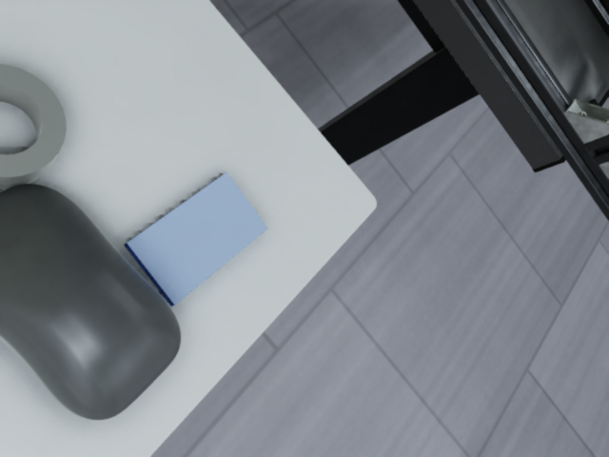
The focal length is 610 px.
Query: Looking at this photo, is the notepad at x=223, y=227 farther from the camera than the mouse at x=51, y=287?
Result: yes
Query: Depth to pixel x=393, y=347, please. Answer in a sentence.
Result: From the lens, pixel x=393, y=347 is about 125.7 cm away.
Query: distance from camera to pixel x=456, y=40? Answer in a sentence.
Result: Pixel x=456, y=40 lies at roughly 45.9 cm from the camera.
Query: Let me know the depth of pixel x=310, y=102. Answer in a sentence.
Result: Pixel x=310, y=102 sits 129.0 cm from the camera.
Query: From where the camera stands, is pixel x=548, y=58 or pixel x=165, y=34 closer? Answer in a sentence.
Result: Comparing pixel x=548, y=58 and pixel x=165, y=34, the smaller distance from the camera belongs to pixel x=165, y=34.
Query: depth of pixel x=252, y=209
Answer in a sentence.
Result: The picture puts pixel x=252, y=209 at a depth of 32.9 cm.
Query: Estimate how far from the lens pixel x=553, y=307 is. Answer in a sentence.
Result: Seen from the camera, pixel x=553, y=307 lies at a depth of 154.4 cm.
Query: Between pixel x=393, y=347 and pixel x=252, y=209, how far is it? Answer in a sentence.
Result: The estimated distance from pixel x=393, y=347 to pixel x=252, y=209 is 98.5 cm.
